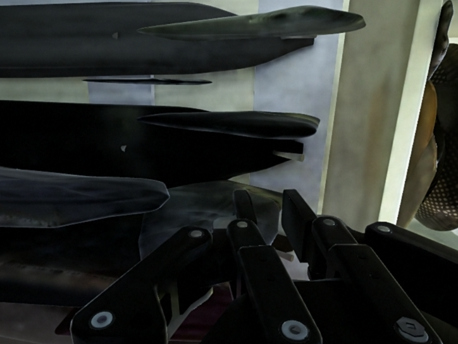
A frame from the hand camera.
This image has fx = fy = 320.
In the end effector's own frame, reaching the spot at pixel 214,69 takes a move of 8 mm to the left, 68 mm up and 441 mm forward.
Measured from the fingertips, the spot at pixel 407,189 is 286 mm away.
